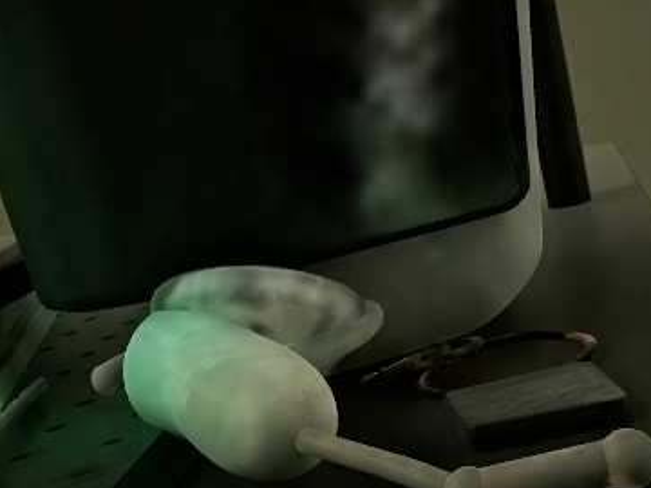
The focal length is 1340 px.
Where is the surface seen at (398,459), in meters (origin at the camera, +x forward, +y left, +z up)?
(0.268, -0.015, -0.043)

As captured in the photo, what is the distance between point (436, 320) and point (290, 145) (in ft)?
0.26

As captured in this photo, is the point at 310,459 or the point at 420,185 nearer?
the point at 310,459

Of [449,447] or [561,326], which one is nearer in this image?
[449,447]

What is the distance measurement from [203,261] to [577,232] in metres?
0.25

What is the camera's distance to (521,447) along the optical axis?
30.6cm

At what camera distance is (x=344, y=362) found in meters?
0.40

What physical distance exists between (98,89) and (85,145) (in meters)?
0.02

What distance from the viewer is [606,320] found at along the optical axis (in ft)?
1.34

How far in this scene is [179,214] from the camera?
35.9 centimetres

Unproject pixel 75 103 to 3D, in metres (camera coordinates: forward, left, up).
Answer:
(0.345, 0.064, 0.036)

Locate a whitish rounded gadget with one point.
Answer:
[212,360]

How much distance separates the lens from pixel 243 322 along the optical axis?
13.70 inches

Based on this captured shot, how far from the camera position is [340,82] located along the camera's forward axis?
0.35 meters

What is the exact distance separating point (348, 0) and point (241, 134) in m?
0.04

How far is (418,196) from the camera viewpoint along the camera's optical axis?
0.37m

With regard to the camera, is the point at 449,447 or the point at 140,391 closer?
the point at 449,447

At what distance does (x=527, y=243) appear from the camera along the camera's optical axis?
0.42m
